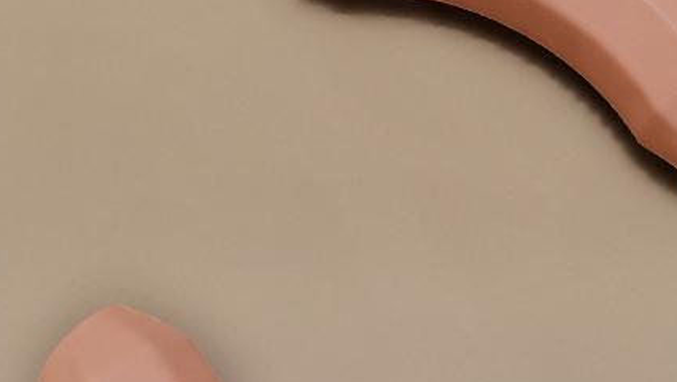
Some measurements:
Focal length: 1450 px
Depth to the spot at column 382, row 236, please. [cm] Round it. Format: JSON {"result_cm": 17}
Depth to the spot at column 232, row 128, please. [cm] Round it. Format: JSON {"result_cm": 18}
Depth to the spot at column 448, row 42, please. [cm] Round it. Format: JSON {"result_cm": 19}
